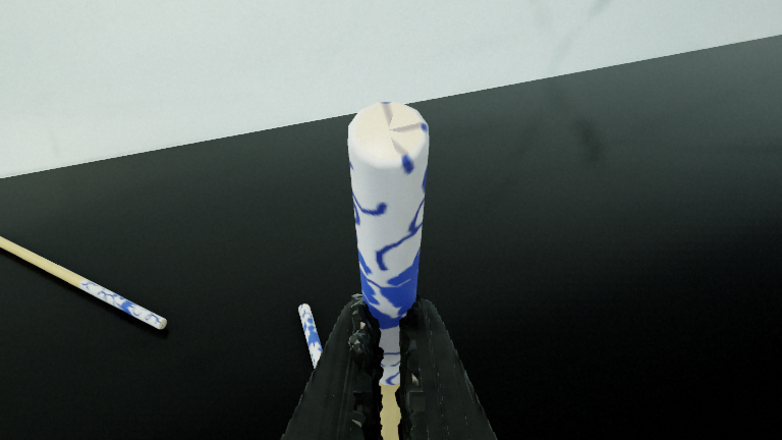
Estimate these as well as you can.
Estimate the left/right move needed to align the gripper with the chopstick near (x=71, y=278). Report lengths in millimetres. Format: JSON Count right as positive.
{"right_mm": -209}
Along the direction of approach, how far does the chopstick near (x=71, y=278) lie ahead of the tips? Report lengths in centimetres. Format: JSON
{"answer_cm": 25.4}
